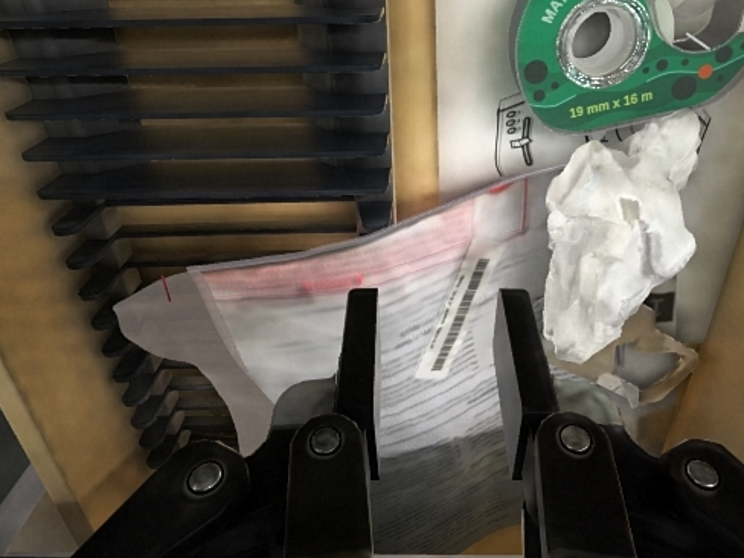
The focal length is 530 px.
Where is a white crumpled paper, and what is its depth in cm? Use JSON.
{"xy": [602, 284], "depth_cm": 22.4}
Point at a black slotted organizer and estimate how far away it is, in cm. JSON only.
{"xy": [218, 163], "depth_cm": 24.5}
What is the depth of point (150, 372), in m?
0.300
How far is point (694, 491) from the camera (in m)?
0.080
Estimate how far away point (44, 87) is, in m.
0.221
